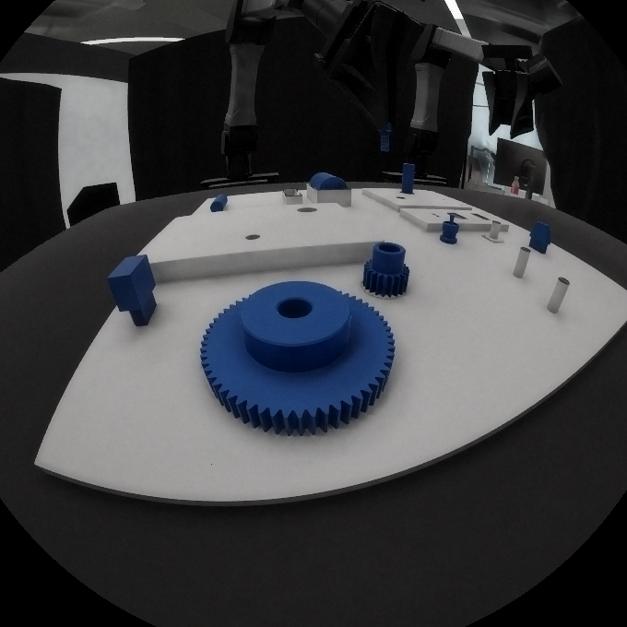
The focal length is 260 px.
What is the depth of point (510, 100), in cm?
27.3
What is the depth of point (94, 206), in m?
1.13
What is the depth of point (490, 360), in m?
0.08
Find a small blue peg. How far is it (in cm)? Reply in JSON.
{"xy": [543, 233], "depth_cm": 16.5}
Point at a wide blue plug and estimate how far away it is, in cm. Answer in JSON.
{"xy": [138, 276], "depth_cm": 9.3}
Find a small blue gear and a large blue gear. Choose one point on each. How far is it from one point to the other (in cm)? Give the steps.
Small blue gear: pixel (384, 265), depth ≈ 11.5 cm
Large blue gear: pixel (283, 360), depth ≈ 6.6 cm
Offset in the image plane ≈ 4.9 cm
Depth offset = 11.5 - 6.6 = 4.9 cm
Distance = sqrt(offset in the image plane^2 + depth offset^2) = sqrt(4.9^2 + 4.9^2) = 6.9 cm
